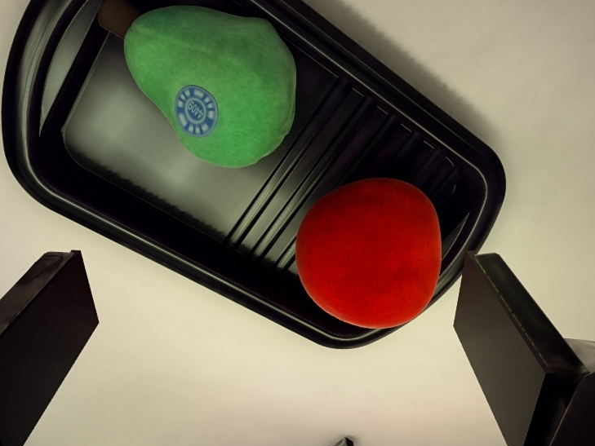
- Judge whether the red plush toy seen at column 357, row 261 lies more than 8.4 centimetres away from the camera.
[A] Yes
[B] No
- A
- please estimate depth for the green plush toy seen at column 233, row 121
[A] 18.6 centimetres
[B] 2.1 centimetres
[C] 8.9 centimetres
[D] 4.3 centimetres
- A
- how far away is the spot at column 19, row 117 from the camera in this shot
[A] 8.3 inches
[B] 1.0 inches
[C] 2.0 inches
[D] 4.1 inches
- A
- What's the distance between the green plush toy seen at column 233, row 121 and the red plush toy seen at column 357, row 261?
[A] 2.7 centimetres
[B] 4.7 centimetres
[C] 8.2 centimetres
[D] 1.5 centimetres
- C
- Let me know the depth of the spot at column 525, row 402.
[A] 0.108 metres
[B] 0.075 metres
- B
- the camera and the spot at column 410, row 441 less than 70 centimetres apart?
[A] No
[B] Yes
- B
